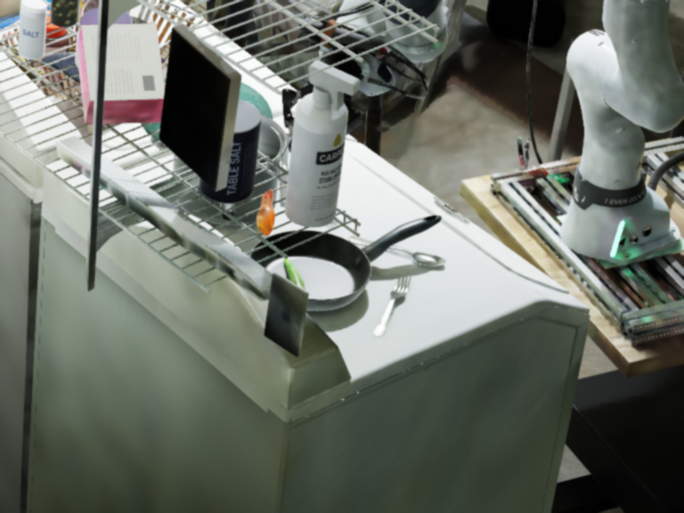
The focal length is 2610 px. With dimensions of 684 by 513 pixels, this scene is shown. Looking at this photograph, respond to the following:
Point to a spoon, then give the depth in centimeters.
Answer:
(425,256), 443.8 centimeters

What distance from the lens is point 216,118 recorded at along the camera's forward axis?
11.811ft

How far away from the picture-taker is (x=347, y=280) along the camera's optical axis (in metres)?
4.355

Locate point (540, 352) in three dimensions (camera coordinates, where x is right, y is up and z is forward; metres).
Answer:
(0.338, -0.163, 4.459)

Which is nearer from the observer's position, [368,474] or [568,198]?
[368,474]

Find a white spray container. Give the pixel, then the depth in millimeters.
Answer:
[313, 154], 3860 millimeters

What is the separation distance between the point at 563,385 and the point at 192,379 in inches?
27.54

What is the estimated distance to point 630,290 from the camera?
15.271 feet

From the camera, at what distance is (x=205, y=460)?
4.310m

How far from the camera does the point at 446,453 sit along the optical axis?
4426mm

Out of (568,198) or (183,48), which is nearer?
(183,48)

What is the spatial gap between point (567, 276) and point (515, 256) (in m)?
0.149

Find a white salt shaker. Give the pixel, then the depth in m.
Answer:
(31, 28), 4.207 m

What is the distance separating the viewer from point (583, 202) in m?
4.640

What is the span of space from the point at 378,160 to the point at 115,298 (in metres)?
0.654

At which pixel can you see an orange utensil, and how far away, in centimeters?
[267,215], 392.7 centimeters

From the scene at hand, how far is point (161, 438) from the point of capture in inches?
173.13

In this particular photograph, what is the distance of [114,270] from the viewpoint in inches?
171.03

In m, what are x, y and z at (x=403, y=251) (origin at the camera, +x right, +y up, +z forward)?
(0.105, 0.008, 4.435)

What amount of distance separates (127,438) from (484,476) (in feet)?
2.038
